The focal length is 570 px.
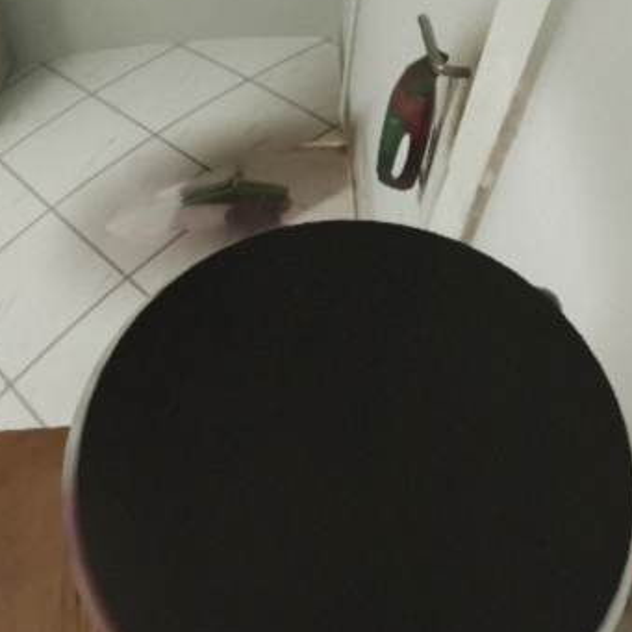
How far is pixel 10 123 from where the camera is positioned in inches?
69.53

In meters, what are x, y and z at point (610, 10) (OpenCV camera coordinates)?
(0.150, -0.176, 0.254)

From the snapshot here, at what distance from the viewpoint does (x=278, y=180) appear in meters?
1.585

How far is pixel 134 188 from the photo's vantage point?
1.569 meters

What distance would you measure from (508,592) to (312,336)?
32 millimetres

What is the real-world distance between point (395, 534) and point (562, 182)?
33.0 cm

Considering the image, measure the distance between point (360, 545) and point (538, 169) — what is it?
0.367 metres

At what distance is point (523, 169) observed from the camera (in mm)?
387

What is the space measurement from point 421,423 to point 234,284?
0.026 metres

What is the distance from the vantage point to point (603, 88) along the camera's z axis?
0.270 metres

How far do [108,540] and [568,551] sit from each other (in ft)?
0.145

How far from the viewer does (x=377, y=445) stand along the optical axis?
5.2cm

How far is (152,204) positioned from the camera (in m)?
1.533

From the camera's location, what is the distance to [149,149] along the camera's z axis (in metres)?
1.659

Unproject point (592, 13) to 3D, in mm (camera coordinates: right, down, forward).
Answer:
(149, -184, 274)

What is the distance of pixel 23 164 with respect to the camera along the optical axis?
1.644 m

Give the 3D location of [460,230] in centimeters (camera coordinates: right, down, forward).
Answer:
(12.9, -8.0, 50.5)

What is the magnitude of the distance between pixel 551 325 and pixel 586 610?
32 millimetres
